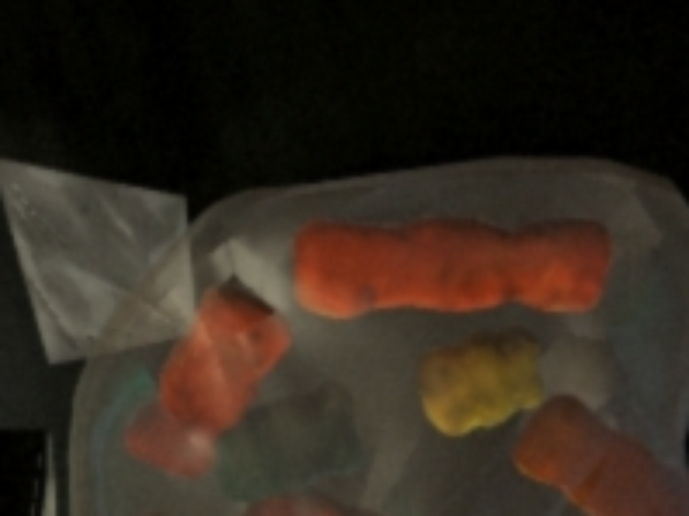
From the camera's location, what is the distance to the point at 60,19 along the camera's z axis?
0.580ft

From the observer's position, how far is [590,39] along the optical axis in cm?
18.9

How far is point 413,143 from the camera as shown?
0.190 meters

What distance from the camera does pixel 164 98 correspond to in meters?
0.182

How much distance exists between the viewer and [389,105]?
187mm

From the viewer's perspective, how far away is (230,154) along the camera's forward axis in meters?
0.186

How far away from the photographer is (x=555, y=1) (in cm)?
18.7
